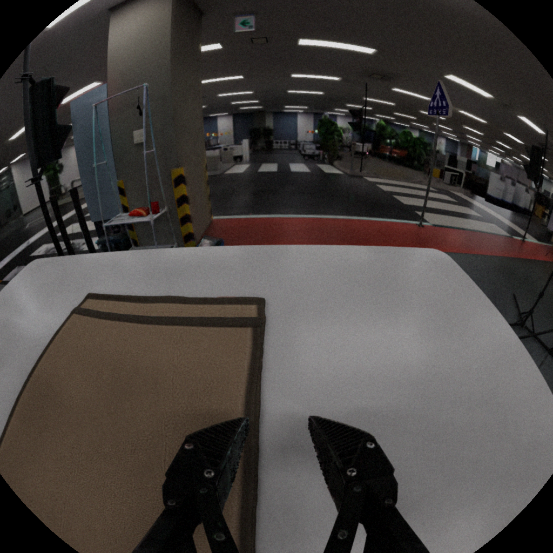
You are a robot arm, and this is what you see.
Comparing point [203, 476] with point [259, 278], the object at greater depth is point [259, 278].
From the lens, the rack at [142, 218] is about 1.682 metres away.
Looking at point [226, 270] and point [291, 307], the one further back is point [226, 270].
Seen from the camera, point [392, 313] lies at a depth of 0.299 metres.
